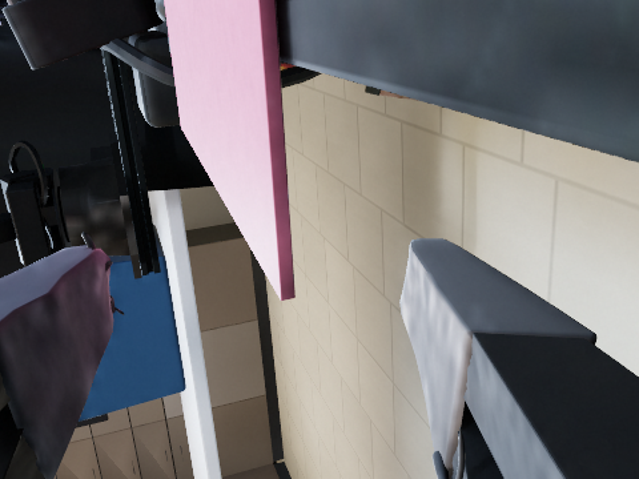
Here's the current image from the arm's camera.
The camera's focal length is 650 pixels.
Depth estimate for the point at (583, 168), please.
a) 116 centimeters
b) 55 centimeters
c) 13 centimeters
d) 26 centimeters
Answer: a
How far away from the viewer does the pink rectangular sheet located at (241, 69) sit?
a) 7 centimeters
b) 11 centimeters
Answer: b
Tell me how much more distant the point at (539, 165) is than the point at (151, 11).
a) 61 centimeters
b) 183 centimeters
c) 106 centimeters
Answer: c
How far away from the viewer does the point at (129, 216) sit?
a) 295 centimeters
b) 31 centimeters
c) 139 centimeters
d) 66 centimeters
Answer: d
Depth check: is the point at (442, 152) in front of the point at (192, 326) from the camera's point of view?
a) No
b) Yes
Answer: a
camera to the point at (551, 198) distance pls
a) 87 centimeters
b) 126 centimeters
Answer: b
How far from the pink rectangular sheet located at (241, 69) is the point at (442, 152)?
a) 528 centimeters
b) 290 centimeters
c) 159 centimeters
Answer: c
